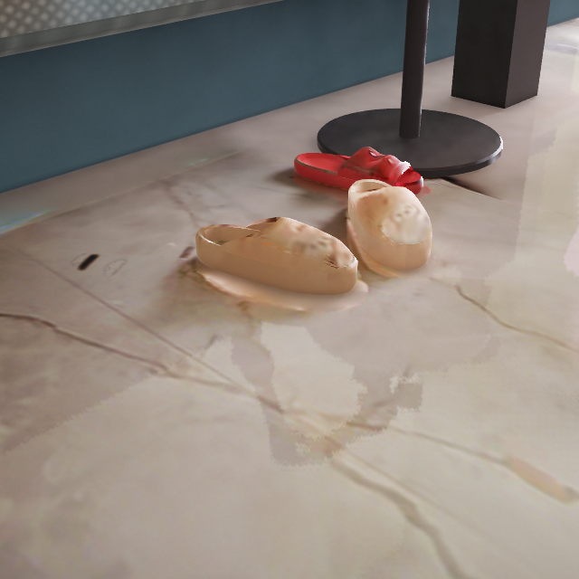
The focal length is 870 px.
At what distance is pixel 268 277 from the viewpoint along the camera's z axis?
1188 millimetres

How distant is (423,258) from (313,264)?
181 millimetres

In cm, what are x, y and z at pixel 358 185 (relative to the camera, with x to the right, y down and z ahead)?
(11.3, -17.0, 142.4)

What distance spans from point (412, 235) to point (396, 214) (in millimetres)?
41

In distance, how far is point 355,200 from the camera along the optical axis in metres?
1.34

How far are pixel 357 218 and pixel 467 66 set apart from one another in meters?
0.78

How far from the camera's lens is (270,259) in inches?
46.22

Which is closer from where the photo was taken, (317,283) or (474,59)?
(317,283)

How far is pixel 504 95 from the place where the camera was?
188.5 centimetres

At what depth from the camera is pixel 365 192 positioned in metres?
1.32

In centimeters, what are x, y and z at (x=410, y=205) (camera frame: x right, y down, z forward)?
(17.6, -12.2, 127.1)

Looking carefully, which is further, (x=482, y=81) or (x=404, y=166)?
(x=482, y=81)

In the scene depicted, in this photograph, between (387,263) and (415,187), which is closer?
(387,263)

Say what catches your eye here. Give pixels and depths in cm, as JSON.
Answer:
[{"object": "beige-pink slipper", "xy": [278, 260], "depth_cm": 116.8}]

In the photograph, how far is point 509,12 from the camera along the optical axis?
5.929ft

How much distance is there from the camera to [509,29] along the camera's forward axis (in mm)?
1821

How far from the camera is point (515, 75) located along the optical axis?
1.88 metres

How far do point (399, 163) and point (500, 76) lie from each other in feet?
1.72
